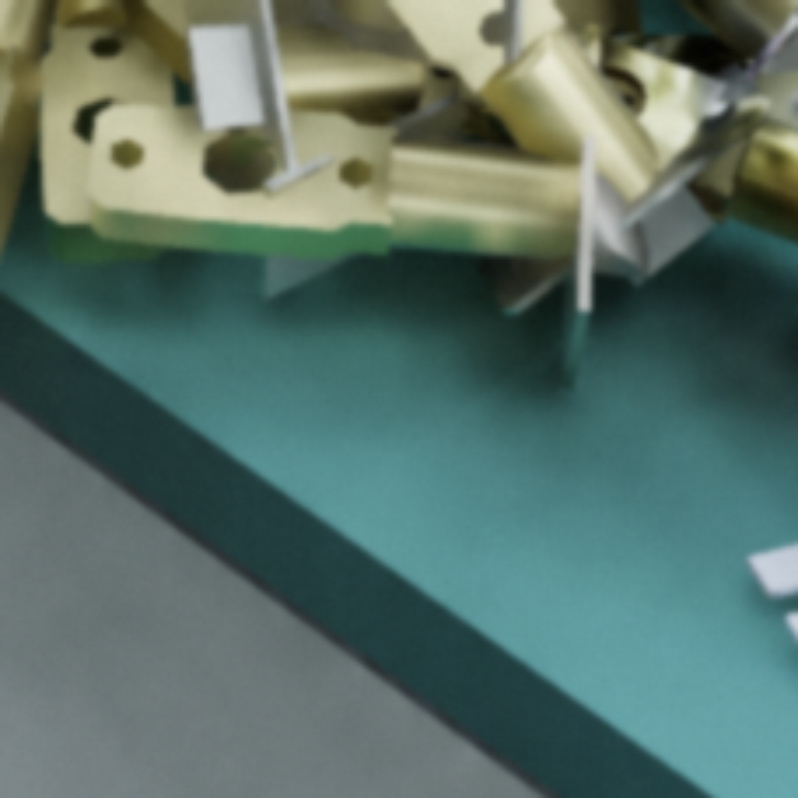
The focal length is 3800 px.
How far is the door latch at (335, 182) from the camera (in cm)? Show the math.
True size ≈ 9.4 cm
Opposite edges: (109, 108), (619, 276)
Apparent size = sqrt((619 - 109)^2 + (276 - 108)^2) = 537 px
Depth = focal length * true size / apparent size = 3800 * 9.4 / 537 = 66.5 cm
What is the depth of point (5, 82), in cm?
69.1
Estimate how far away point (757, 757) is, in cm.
60.9
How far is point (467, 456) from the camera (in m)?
0.657
